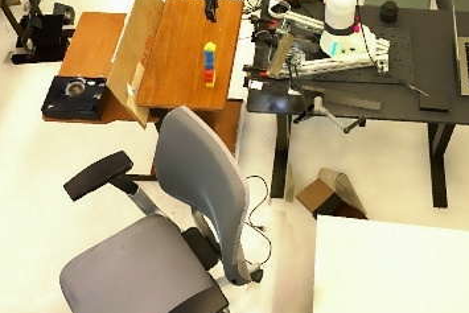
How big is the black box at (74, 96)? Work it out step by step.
Actual size ≈ 24.1 cm
Endpoints: (46, 95), (108, 98)
Size in the image = √((108 − 46)² + (98 − 95)²) = 62 px
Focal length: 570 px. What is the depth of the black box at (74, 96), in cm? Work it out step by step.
Depth = focal length × actual size ÷ size in the image = 570 × 24.1 ÷ 62 = 221.6 cm
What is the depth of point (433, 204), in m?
2.749
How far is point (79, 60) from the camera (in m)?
2.502
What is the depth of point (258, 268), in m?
2.522
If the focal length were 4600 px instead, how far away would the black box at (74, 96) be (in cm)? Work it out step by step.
Depth = focal length × actual size ÷ size in the image = 4600 × 24.1 ÷ 62 = 1788.1 cm
